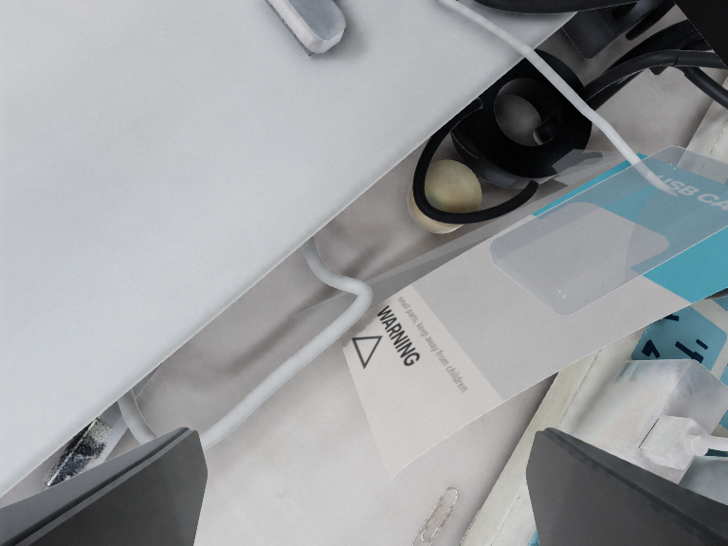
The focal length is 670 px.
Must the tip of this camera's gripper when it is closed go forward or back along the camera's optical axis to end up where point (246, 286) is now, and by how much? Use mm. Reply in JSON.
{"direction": "forward", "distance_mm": 125}

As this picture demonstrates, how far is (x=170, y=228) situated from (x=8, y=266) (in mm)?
51

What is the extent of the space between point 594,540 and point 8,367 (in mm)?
189

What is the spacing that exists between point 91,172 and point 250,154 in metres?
0.052

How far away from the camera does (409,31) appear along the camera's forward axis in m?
0.250

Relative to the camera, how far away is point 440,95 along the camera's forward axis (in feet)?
0.816

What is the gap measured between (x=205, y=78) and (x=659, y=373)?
0.195 m

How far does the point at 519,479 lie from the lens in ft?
0.884

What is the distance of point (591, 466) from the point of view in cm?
7.6

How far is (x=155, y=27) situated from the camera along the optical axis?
0.760 feet

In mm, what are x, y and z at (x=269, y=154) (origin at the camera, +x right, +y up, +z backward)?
(-33, 41, -233)

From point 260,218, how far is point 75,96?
0.073m

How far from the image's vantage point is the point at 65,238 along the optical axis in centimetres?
21.6

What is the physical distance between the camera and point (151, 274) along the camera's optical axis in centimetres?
21.9

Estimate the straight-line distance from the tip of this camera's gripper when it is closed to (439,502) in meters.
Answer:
0.198

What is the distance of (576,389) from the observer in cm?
27.5

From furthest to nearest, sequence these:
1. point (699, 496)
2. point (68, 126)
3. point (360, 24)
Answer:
1. point (360, 24)
2. point (68, 126)
3. point (699, 496)

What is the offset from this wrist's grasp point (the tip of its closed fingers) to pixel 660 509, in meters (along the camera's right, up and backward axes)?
(0.026, 0.005, 0.041)

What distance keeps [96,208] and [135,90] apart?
4.3 centimetres

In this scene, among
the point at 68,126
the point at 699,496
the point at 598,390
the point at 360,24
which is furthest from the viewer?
the point at 598,390

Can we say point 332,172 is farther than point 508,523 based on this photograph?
No

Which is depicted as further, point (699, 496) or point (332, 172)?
point (332, 172)

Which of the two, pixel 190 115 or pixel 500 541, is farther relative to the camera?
pixel 500 541

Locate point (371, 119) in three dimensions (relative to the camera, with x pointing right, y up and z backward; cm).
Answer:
(0.3, 5.5, -24.2)

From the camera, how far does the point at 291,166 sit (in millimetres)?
234

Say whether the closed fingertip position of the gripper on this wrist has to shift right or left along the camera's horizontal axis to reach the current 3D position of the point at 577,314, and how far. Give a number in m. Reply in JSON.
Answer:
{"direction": "right", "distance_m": 0.071}

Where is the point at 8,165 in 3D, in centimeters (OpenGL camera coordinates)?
(-11.4, 3.5, -21.6)
